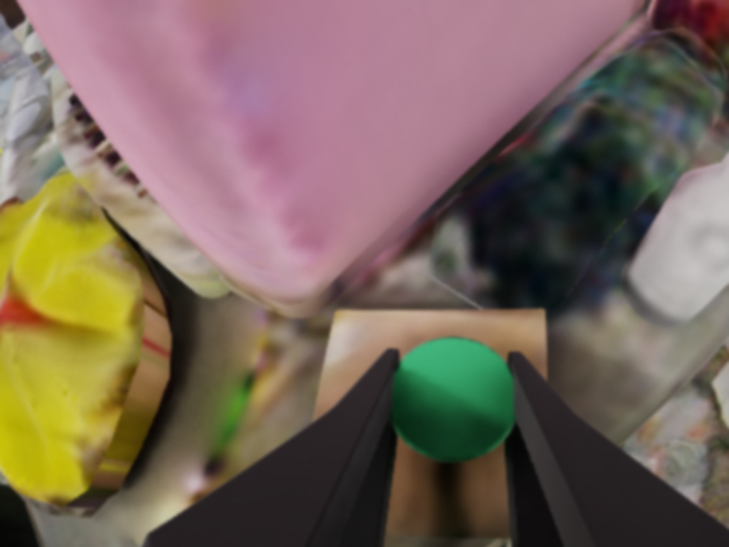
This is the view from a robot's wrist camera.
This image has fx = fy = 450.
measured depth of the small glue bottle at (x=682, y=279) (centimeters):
10.6
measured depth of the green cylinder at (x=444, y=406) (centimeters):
9.3
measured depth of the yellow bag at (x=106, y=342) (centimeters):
13.1
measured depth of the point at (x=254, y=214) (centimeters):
10.0
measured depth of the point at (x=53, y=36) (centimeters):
5.9
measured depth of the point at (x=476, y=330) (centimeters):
12.6
